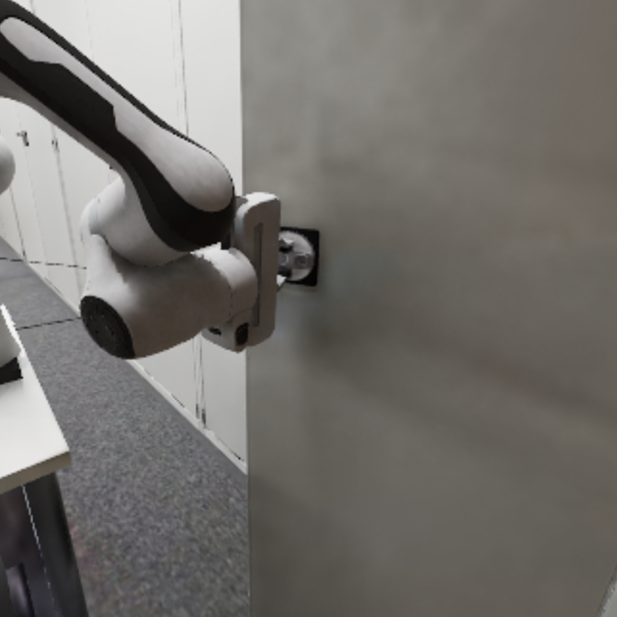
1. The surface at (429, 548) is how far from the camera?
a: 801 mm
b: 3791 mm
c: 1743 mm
a
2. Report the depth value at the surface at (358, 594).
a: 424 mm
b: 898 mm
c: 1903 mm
b
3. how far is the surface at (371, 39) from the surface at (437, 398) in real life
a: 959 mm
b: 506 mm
b
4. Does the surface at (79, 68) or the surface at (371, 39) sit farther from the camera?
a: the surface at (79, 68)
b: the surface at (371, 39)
b
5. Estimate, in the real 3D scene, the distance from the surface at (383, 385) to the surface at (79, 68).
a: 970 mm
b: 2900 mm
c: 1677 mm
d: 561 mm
d
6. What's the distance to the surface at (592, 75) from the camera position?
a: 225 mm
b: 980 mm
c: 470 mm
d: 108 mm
c
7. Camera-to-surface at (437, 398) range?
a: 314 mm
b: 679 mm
b
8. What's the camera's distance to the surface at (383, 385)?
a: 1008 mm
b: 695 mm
b
